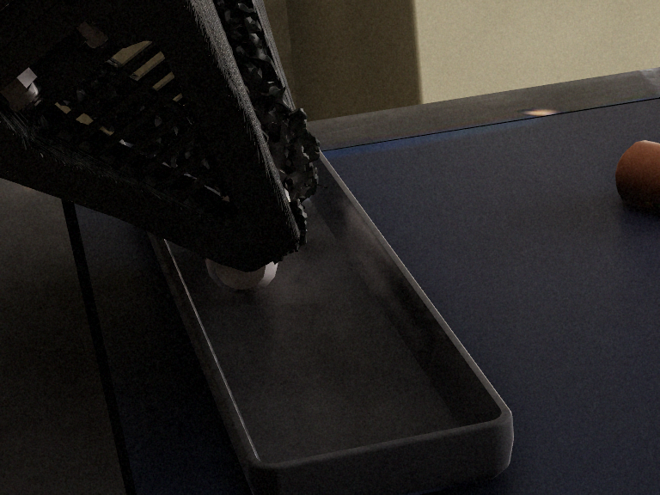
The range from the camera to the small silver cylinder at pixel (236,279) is 16.3 in.
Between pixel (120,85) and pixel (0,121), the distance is 2.2 in.
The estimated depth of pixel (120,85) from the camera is 17.1 in.
